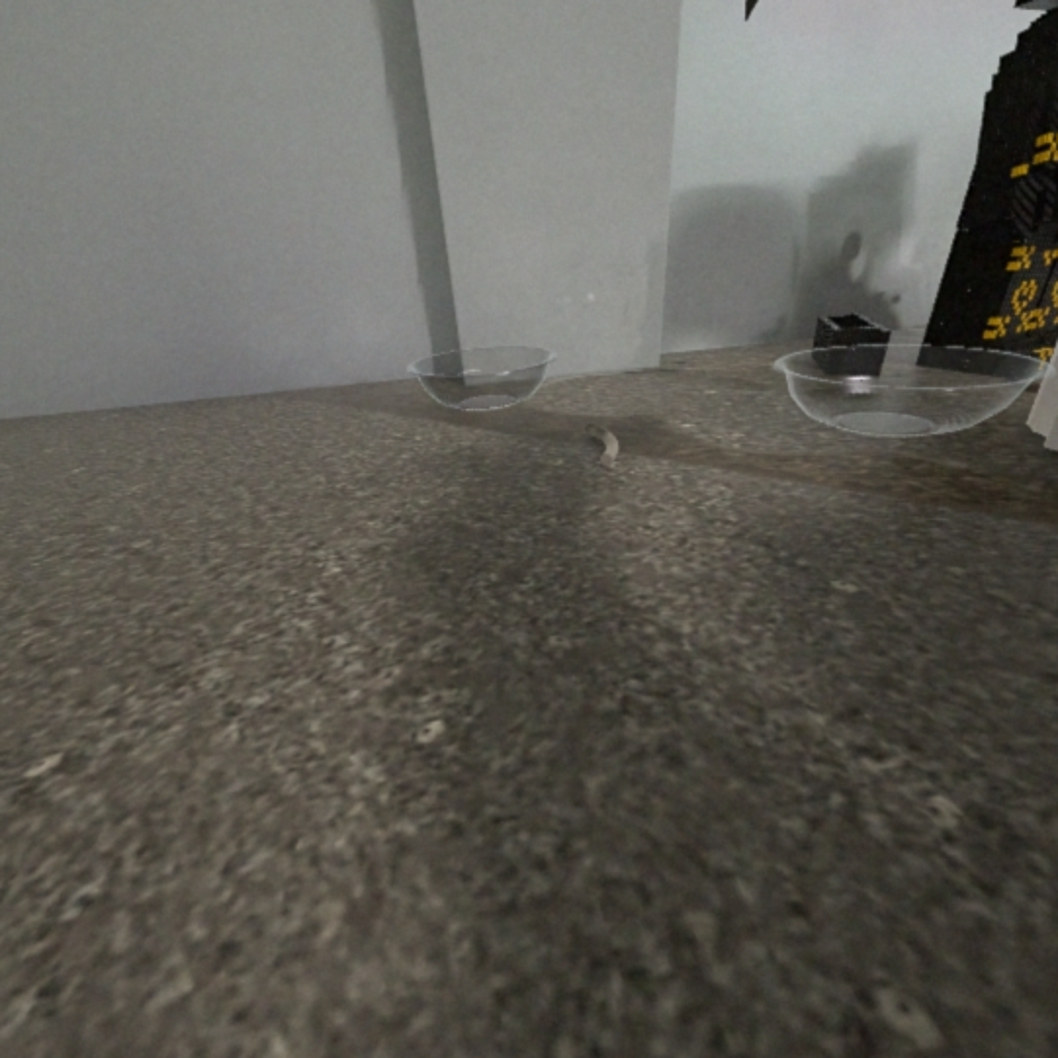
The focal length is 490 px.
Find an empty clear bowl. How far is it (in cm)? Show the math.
Location: (501, 382)
Edge pixels: (418, 378), (545, 378)
Size in pixels = 545 - 418 = 127 px
True size ≈ 14.0 cm
Depth = focal length · true size / size in pixels = 490 · 14.0 / 127 = 54.0 cm
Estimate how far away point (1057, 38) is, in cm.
38.5
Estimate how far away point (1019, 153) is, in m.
0.401
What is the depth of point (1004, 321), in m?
0.498
